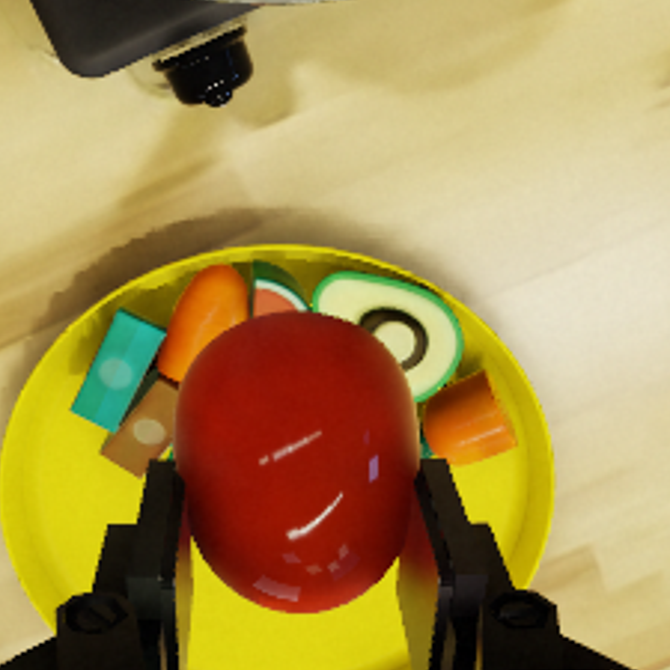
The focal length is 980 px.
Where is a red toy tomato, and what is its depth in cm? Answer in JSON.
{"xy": [299, 424], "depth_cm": 15.6}
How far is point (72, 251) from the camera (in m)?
0.398
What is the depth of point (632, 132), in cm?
37.3
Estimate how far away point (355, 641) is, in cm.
48.1
